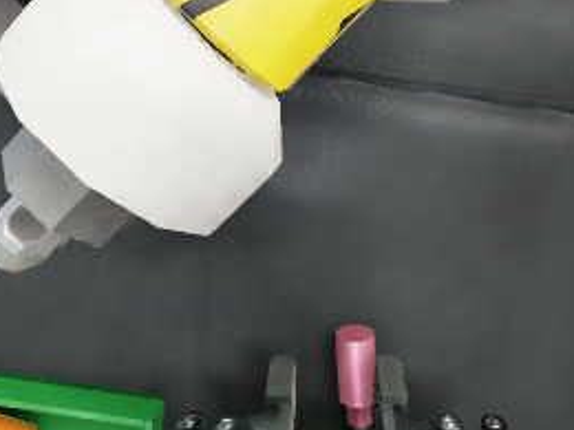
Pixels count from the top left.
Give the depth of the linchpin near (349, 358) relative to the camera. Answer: I'd estimate 19.8 cm.
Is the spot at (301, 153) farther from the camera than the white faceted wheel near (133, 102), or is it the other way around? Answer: That would be the spot at (301, 153).
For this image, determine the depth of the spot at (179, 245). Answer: The spot at (179, 245) sits about 21.0 cm away.
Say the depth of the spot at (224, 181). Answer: Depth: 8.4 cm.
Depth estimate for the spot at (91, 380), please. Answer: Roughly 23.0 cm.
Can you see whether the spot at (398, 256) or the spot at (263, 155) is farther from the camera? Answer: I think the spot at (398, 256).
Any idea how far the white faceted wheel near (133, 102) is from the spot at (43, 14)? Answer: I'd say 2.0 cm.
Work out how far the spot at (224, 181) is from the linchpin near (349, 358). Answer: That's roughly 13.1 cm.
